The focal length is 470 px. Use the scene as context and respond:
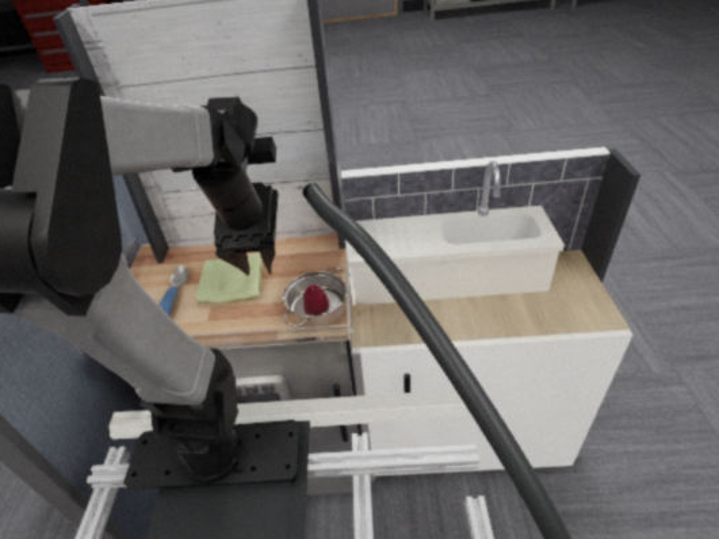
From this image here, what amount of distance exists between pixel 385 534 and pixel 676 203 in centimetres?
165.8

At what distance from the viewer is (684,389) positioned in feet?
4.16

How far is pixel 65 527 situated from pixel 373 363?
34.83 inches

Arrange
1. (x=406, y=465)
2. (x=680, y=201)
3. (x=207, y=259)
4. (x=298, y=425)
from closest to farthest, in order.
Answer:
(x=406, y=465) < (x=298, y=425) < (x=207, y=259) < (x=680, y=201)

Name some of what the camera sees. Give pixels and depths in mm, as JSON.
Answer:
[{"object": "silver metal pan", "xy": [332, 285], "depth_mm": 762}, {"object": "spoon", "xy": [182, 271], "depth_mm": 825}, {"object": "dark red rounded cone", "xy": [313, 305], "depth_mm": 713}]

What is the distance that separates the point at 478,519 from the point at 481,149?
2048 mm

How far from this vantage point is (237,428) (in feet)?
1.88

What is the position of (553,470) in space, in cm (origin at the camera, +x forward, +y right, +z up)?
(112.9, 45.2, -47.2)

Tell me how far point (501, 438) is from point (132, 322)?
269 mm

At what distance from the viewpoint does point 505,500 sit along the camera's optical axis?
1084mm

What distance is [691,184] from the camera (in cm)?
196.6

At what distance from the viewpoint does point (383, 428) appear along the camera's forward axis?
97.9 cm

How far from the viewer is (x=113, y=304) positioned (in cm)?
31.7

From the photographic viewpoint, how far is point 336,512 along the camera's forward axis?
108.4 cm

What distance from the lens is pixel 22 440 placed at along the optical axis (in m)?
0.60

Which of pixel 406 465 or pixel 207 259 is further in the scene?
pixel 207 259

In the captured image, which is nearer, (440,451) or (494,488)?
(440,451)

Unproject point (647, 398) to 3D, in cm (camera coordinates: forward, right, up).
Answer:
(125.5, 74.4, -33.5)
